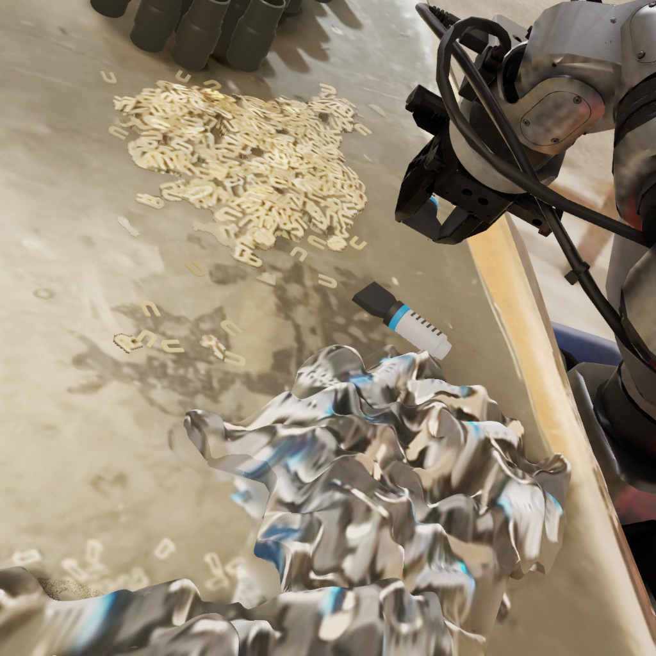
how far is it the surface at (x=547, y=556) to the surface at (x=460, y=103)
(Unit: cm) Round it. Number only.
24
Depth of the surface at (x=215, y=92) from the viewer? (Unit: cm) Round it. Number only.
103
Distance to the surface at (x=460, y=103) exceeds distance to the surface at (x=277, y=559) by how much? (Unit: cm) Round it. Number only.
14
